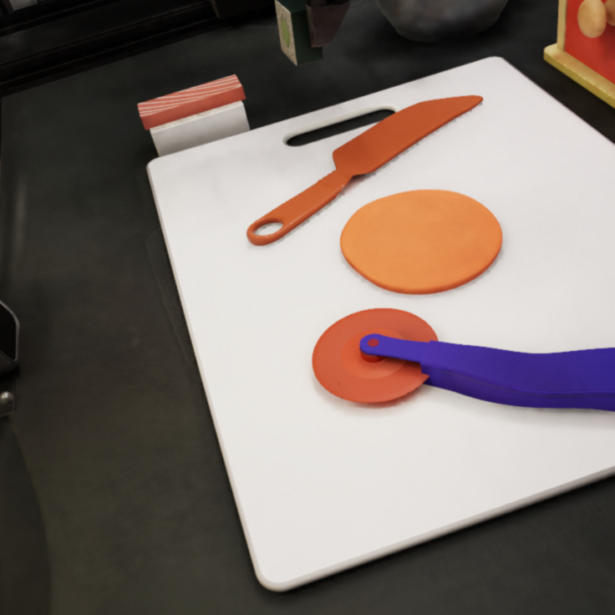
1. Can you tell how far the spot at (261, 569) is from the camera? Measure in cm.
27.6 centimetres
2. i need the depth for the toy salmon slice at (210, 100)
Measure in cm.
54.5 centimetres
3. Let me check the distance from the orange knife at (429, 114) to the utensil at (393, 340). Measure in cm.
23.1 centimetres
